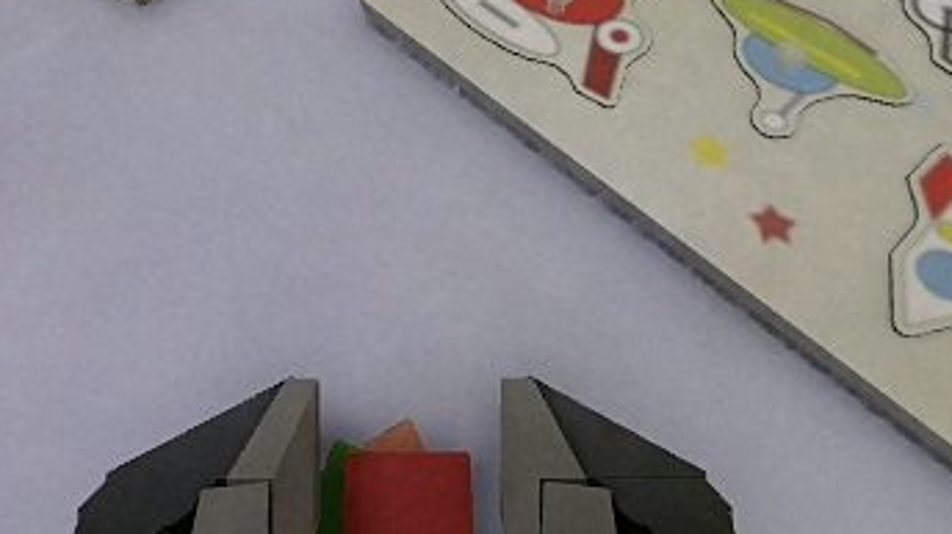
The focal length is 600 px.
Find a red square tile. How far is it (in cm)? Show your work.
Pixel: (422, 532)
Edges: (341, 527), (473, 527)
Span in the image = 473 − 341 = 132 px
Real span ≈ 2.6 cm
Depth = focal length × real span ÷ span in the image = 600 × 2.6 ÷ 132 = 11.8 cm
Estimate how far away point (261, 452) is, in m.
0.084
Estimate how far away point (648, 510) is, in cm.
7.1
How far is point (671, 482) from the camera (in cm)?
7.7
